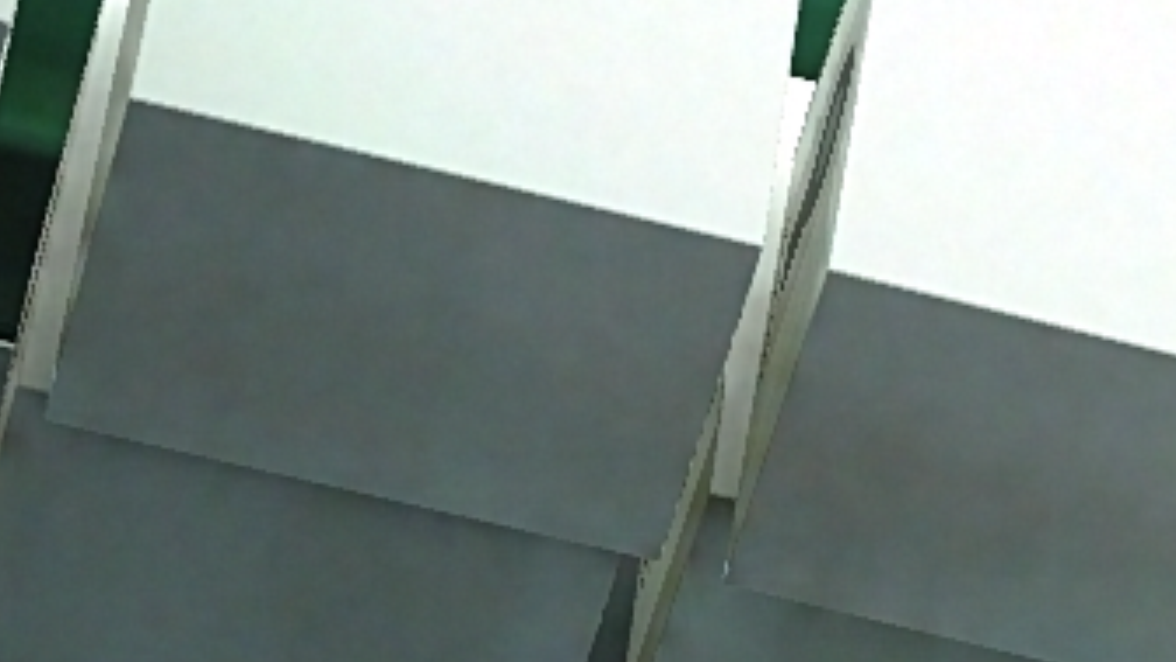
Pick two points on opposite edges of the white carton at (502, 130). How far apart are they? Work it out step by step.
Real size ≈ 16.0 cm
Opposite edges: (119, 42), (771, 192)
Size in the image = √((771 - 119)² + (192 - 42)²) = 669 px
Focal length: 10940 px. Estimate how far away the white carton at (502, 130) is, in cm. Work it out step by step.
Distance = focal length × real size / size in the image = 10940 × 16.0 / 669 = 261.6 cm
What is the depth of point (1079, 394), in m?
2.655
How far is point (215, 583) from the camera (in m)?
2.745
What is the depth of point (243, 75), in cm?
262.1
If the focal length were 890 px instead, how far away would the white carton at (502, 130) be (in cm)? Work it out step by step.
Distance = focal length × real size / size in the image = 890 × 16.0 / 669 = 21.3 cm
